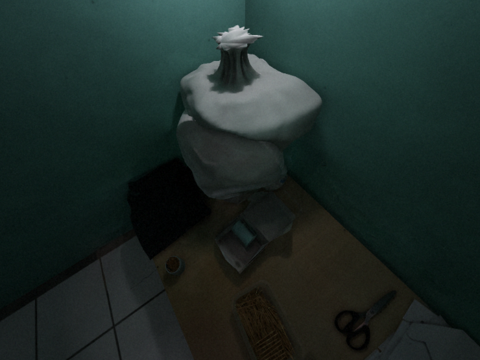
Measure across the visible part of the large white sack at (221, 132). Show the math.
Actual span: about 34.8 cm
Opposite edges: (187, 165), (283, 73)
Apparent span = sqrt((283 - 187)^2 + (165 - 73)^2) = 133 px
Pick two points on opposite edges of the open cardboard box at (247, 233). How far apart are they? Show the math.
Actual span: about 26.2 cm
Opposite edges: (223, 257), (282, 201)
Apparent span = sqrt((282 - 223)^2 + (257 - 201)^2) = 81 px
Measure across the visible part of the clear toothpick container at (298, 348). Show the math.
Actual span: about 12.0 cm
Opposite edges: (245, 342), (289, 320)
Apparent span = sqrt((289 - 245)^2 + (342 - 320)^2) = 49 px
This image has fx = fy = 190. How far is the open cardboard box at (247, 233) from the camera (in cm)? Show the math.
Depth = focal length * actual span / apparent span = 190 * 26.2 / 81 = 61.5 cm
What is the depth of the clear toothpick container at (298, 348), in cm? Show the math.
Depth = focal length * actual span / apparent span = 190 * 12.0 / 49 = 46.5 cm
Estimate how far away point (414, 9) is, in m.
0.277
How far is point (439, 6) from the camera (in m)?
0.257
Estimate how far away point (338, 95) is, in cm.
44.2
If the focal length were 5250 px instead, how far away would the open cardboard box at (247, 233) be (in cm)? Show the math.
Depth = focal length * actual span / apparent span = 5250 * 26.2 / 81 = 1698.1 cm
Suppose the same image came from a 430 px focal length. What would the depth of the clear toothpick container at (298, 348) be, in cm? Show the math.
Depth = focal length * actual span / apparent span = 430 * 12.0 / 49 = 105.3 cm
